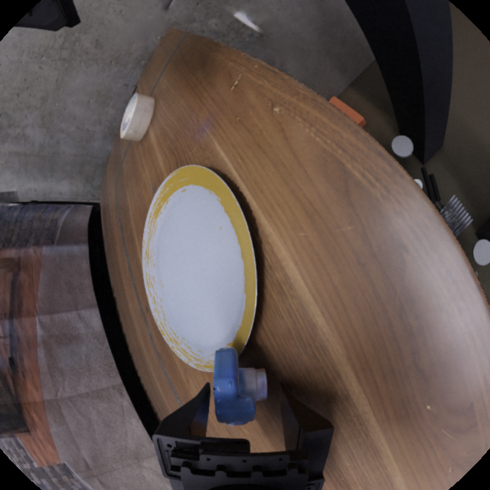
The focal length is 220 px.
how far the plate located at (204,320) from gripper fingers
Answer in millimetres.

approximately 101mm

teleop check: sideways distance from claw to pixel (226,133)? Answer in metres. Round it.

left: 0.02m

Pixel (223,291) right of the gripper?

nope

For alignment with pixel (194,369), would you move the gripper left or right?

left

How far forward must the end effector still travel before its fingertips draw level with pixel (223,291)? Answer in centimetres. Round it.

approximately 4cm

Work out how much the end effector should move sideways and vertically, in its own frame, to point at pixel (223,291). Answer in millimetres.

left: 23mm, up: 91mm

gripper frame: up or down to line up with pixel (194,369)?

down

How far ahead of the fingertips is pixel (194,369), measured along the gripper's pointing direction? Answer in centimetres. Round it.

approximately 11cm

